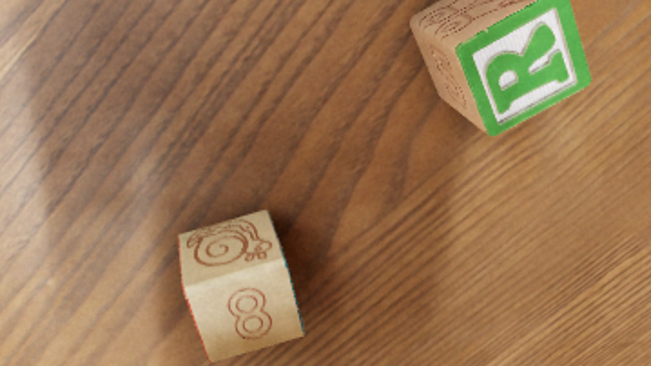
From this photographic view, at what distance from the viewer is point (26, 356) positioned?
0.660ft

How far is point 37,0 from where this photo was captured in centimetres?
14.9

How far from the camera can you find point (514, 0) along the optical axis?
0.160 metres

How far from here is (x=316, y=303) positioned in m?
0.223

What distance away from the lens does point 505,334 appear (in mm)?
255

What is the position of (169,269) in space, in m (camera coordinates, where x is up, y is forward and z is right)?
(-0.029, 0.200, -0.052)

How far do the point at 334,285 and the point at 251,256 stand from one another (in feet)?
0.173

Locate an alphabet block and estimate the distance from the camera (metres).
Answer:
(225,292), 0.172 metres

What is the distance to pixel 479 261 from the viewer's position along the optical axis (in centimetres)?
23.3

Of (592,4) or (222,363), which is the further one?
(222,363)

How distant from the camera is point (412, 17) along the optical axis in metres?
0.179

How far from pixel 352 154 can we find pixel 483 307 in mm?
88

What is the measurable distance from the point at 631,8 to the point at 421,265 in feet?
0.344

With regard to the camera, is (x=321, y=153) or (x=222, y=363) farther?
(x=222, y=363)

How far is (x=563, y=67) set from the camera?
0.166m

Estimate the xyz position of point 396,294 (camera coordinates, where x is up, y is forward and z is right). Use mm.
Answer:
(-40, 230, 24)

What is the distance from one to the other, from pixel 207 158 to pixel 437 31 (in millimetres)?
75

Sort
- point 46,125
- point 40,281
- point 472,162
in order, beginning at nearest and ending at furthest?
point 46,125
point 40,281
point 472,162
